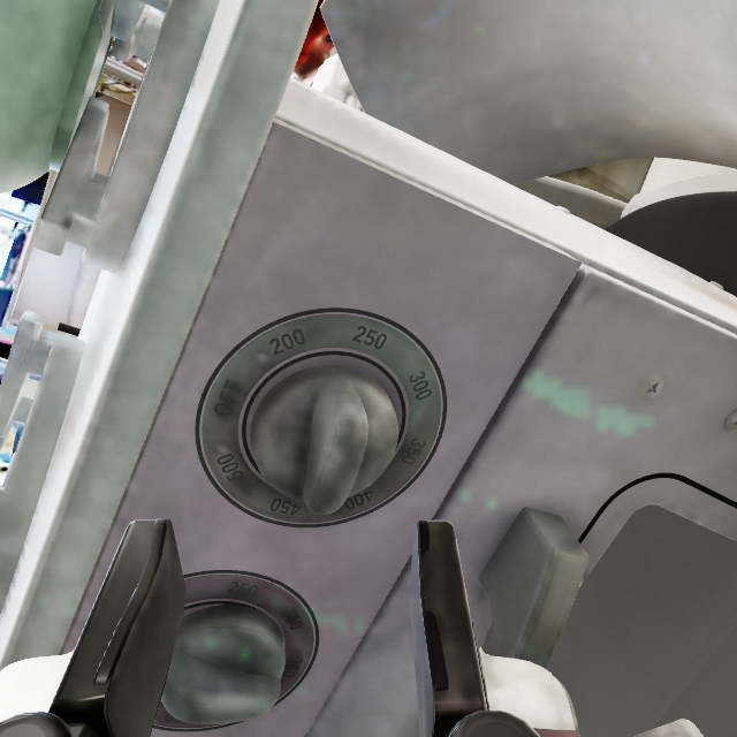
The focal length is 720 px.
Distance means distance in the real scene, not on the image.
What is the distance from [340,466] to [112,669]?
62mm

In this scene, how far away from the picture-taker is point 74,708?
0.092m

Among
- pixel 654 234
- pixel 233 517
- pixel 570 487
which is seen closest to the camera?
pixel 233 517

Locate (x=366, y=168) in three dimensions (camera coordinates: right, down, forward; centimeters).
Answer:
(0.0, -4.0, 14.2)

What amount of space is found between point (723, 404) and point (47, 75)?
200 mm

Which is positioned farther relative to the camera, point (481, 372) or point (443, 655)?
point (481, 372)

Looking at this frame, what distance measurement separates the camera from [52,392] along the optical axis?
24.9cm

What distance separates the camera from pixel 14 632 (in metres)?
0.167

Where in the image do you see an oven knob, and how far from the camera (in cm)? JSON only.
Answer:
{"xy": [324, 408], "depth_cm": 15.0}

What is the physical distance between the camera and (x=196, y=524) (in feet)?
0.562

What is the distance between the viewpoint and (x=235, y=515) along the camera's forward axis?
173mm

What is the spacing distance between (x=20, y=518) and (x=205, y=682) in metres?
0.096

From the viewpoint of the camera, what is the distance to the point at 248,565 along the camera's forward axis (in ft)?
0.594

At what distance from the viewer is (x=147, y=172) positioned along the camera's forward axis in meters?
0.187

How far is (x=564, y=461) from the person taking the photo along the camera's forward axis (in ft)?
0.619

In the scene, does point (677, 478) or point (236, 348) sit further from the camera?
point (677, 478)

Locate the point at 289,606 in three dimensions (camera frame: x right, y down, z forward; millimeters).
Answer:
(-21, 63, 190)
